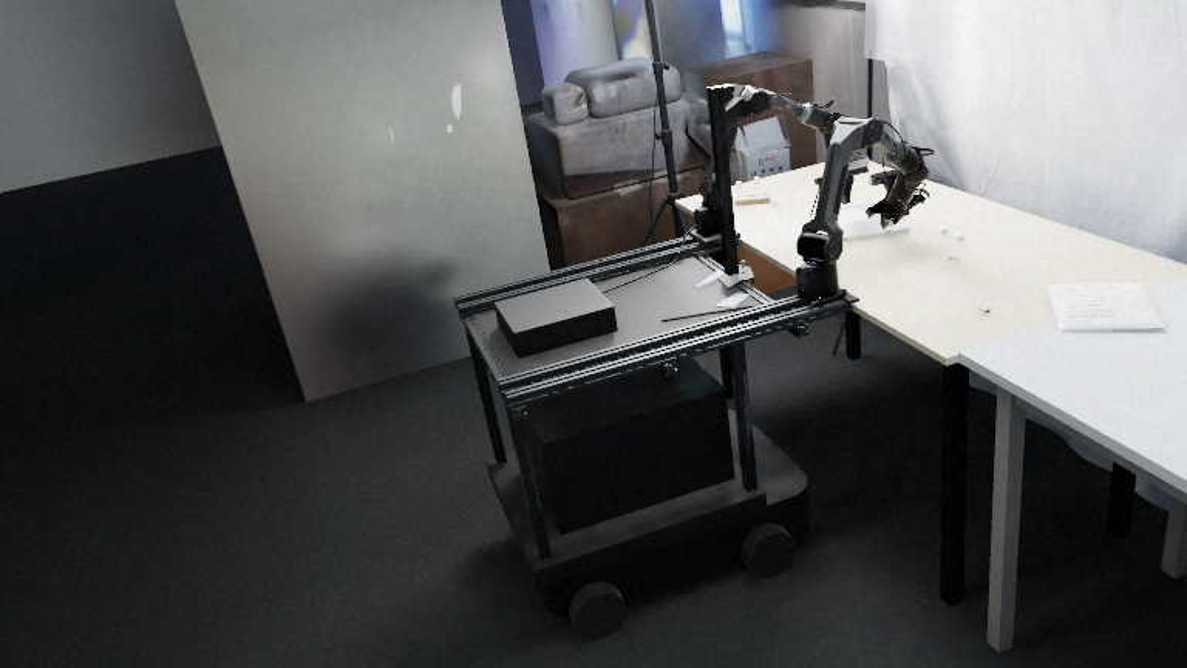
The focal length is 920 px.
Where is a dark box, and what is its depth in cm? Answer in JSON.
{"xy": [547, 320], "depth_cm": 223.5}
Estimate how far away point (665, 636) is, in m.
2.336
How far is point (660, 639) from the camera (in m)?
2.329
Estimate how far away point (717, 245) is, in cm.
269.7
